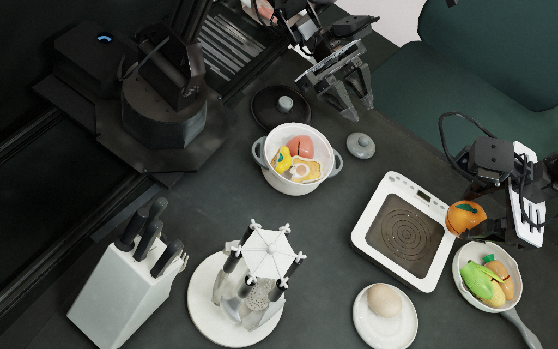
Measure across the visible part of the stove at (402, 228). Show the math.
Physical size: about 15.3 cm
Edge pixels: (367, 205), (446, 258)
Size in the image = sqrt((446 - 367)^2 + (258 - 205)^2) = 95 px
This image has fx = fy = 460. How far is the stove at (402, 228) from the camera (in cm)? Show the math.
Distance from the camera = focal length * physical size / size in the image = 460 * 15.3 / 95 = 74.1 cm
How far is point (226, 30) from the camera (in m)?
0.92
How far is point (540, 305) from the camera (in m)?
0.79
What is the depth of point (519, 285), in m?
0.77
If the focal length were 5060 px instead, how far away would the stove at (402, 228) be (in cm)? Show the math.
Distance from the camera = focal length * physical size / size in the image = 5060 * 15.3 / 95 = 814.9 cm
